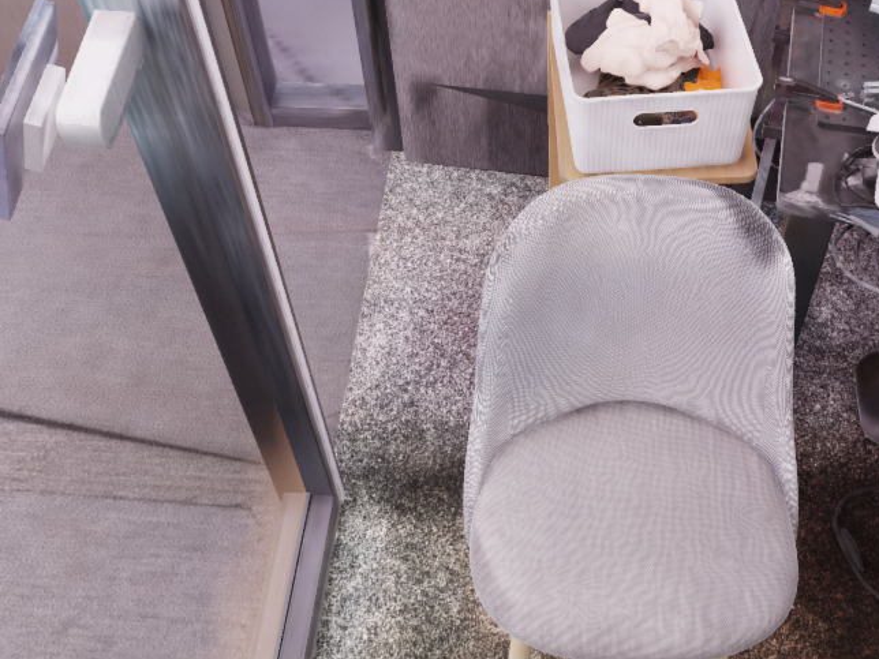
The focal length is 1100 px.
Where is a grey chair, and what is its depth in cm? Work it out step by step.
Position in the image: (612, 285)
Edges: (466, 445), (794, 445)
Size in the image = 794 − 466 = 328 px
Actual size ≈ 48.4 cm
Depth = focal length × actual size / size in the image = 1100 × 48.4 / 328 = 162.3 cm
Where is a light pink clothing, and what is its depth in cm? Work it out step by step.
Position in the image: (669, 36)
Edges: (607, 23), (704, 53)
Size in the image = √((704 − 607)² + (53 − 23)²) = 102 px
Actual size ≈ 16.3 cm
Depth = focal length × actual size / size in the image = 1100 × 16.3 / 102 = 175.8 cm
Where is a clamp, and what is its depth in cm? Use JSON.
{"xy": [801, 86], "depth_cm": 160.2}
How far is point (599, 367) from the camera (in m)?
1.679
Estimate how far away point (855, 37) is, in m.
1.712
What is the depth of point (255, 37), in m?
2.589
